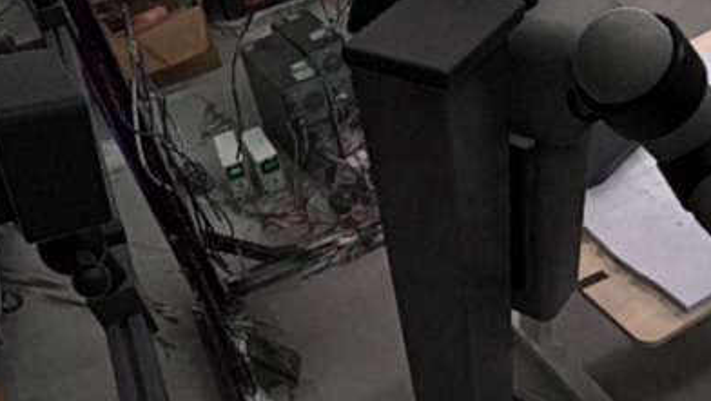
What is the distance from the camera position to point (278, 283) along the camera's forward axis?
2.149 m

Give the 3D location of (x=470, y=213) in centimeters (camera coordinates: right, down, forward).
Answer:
(11.1, 1.3, 66.9)

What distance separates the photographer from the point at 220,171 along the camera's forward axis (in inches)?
104.49

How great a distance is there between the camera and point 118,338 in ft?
2.389

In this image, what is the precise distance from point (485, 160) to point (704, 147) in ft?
0.702

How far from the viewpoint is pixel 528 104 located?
70.3 cm

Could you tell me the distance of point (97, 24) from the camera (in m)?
1.527

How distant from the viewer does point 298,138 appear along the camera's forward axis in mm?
2445

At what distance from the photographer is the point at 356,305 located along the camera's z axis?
2.026 meters

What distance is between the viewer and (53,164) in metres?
0.580

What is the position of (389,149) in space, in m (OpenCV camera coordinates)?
(0.031, -0.046, 0.652)

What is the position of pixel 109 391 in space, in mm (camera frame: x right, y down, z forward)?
(-695, 540, 1938)

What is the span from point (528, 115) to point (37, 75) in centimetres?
45.5

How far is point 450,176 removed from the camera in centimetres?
62.0
